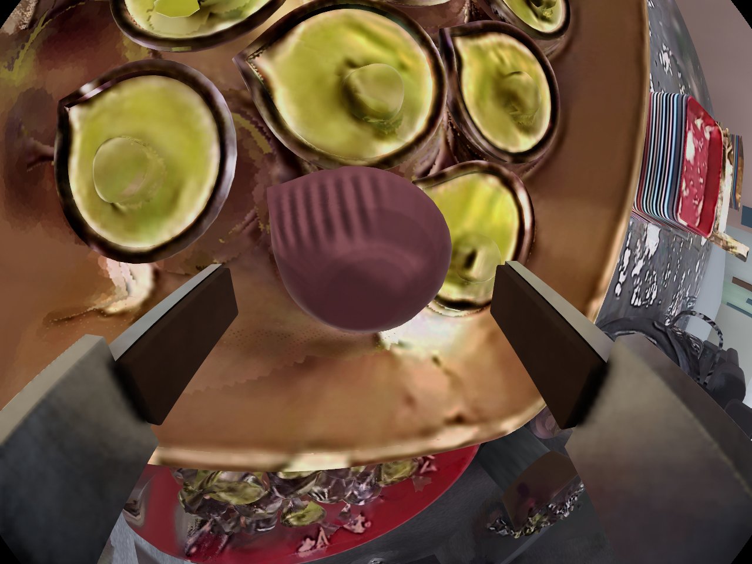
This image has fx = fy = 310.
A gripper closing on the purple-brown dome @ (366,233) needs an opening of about 6.1 cm.
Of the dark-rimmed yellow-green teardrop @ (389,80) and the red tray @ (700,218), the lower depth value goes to the dark-rimmed yellow-green teardrop.
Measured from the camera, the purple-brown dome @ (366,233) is 9.1 cm away.
